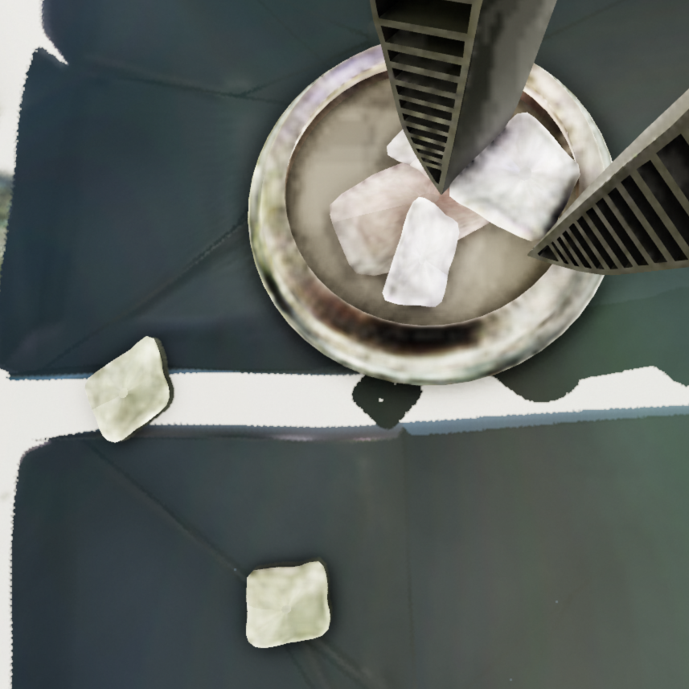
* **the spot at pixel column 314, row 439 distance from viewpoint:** 14.1 cm.
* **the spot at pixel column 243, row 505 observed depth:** 14.3 cm.
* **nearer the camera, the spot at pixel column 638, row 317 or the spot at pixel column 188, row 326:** The spot at pixel column 638, row 317.
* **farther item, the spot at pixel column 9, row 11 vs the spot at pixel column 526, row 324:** The spot at pixel column 9, row 11.
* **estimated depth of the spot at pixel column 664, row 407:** 12.6 cm.
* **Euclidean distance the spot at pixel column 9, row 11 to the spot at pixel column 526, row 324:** 24.6 cm.
